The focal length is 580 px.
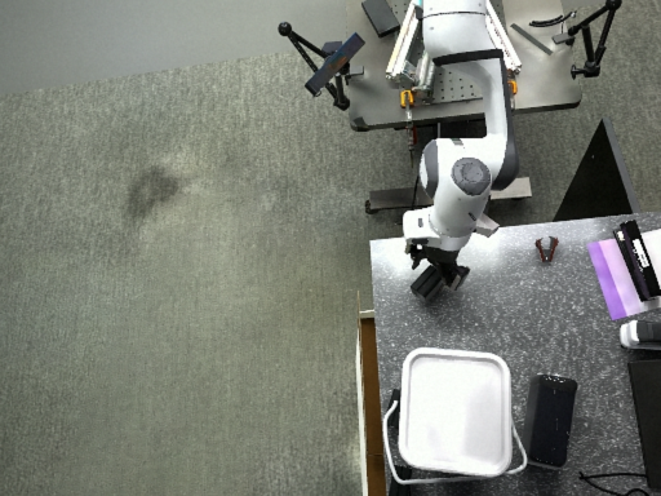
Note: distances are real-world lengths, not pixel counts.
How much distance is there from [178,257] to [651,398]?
181.6cm

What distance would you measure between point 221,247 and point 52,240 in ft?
2.590

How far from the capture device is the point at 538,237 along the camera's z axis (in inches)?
51.69

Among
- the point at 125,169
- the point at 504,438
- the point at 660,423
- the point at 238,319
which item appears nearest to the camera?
the point at 504,438

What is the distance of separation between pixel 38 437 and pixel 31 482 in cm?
16.3

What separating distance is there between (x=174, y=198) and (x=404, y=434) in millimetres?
1825

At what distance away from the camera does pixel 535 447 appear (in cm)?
107.9

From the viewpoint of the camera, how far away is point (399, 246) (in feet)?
4.473

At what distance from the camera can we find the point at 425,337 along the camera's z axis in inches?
50.36

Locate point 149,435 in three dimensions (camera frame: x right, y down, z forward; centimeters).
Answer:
(-68.0, 70.4, 218.7)

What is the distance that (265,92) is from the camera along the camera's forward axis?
2644 millimetres

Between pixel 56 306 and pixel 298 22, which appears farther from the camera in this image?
pixel 298 22

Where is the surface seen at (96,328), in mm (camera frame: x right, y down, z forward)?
(-956, 329, 2380)

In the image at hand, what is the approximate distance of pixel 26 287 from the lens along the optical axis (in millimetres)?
2506

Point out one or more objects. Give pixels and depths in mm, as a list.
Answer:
- black stapler (631, 237): 1221 mm
- black electric pencil sharpener (537, 428): 1088 mm

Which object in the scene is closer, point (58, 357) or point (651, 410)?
point (651, 410)

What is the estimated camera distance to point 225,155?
8.408 ft

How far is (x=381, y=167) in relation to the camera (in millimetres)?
2408
